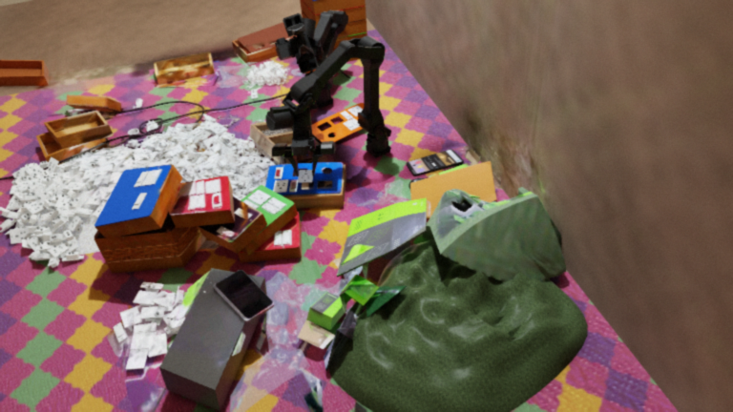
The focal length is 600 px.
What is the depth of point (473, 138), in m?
1.964
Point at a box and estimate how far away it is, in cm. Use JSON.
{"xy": [215, 208], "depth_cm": 158.9}
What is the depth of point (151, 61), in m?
2.665
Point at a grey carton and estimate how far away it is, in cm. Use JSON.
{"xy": [210, 333], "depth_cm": 139.6}
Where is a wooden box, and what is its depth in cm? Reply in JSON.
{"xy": [78, 128], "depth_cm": 220.3}
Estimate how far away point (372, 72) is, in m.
1.817
